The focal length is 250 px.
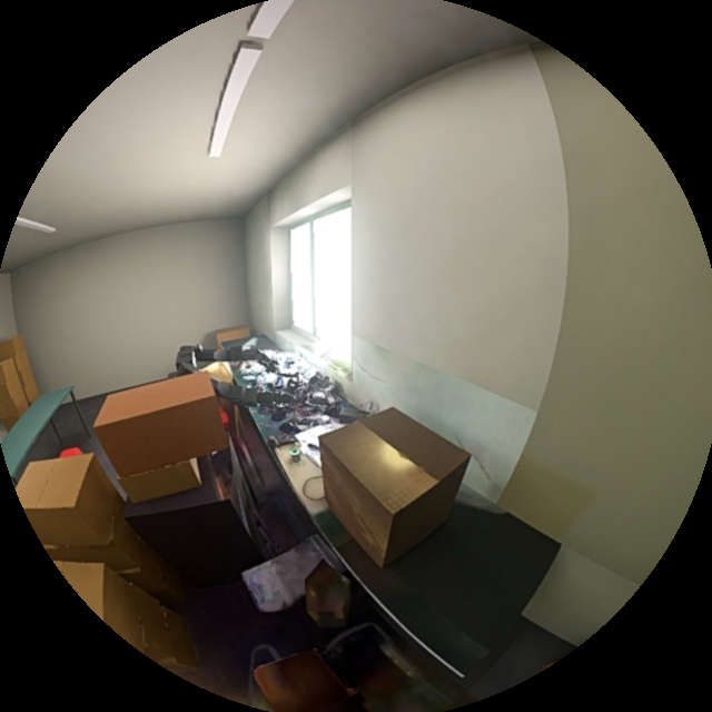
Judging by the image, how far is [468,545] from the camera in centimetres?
73.3

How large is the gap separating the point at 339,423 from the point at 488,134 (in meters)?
1.721

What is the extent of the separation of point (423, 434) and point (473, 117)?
1.267m

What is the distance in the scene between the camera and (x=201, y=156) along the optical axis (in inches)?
50.72

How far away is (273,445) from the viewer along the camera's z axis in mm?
1320

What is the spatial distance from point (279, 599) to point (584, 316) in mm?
1672

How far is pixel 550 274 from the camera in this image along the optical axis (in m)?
0.608

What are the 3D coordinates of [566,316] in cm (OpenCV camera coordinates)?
(66.1, -12.4, 59.2)

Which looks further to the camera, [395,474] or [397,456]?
[397,456]

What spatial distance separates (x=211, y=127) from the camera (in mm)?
942

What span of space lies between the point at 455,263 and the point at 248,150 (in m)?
1.841

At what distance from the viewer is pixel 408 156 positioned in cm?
91.8

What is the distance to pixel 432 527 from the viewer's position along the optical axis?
0.795 metres

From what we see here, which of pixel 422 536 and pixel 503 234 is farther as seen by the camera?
pixel 422 536

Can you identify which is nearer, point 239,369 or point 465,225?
point 465,225

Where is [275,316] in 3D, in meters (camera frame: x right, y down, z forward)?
(-1.020, -0.500, 3.059)

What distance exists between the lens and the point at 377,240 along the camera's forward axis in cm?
124.8

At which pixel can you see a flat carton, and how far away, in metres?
(139, 484), 0.695 metres

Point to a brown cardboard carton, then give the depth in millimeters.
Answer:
(179, 406), 781 millimeters
